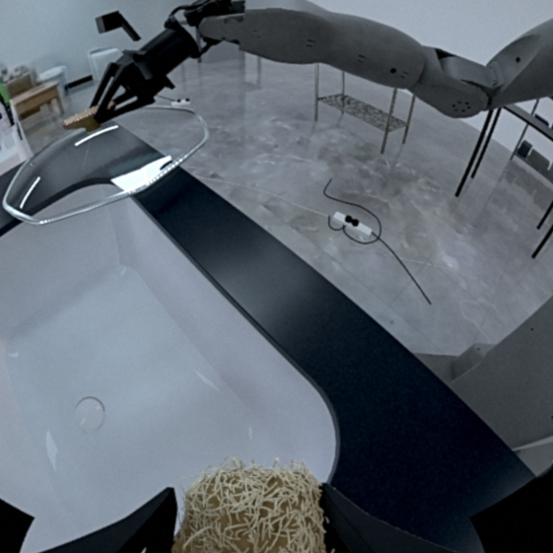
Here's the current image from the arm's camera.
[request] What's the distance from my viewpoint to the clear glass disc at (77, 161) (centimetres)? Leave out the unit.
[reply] 27.8
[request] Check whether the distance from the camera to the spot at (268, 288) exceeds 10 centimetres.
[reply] Yep.
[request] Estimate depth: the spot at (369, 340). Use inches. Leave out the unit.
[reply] 8.9
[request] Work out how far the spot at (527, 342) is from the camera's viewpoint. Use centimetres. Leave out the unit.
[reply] 34.0
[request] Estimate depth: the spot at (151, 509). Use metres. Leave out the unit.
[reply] 0.071
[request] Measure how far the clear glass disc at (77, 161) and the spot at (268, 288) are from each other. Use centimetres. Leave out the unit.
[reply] 26.8
